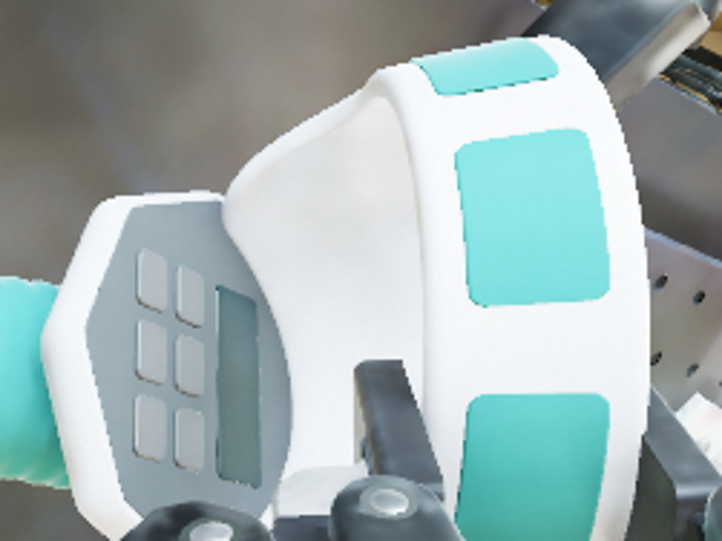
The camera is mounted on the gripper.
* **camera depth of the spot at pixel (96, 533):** 33.4 cm.
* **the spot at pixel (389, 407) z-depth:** 15.1 cm.
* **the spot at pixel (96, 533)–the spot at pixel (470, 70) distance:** 21.3 cm.
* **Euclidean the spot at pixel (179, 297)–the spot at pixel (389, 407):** 6.2 cm.
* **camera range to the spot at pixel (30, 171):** 25.9 cm.
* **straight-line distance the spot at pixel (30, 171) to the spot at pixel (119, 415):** 9.5 cm.
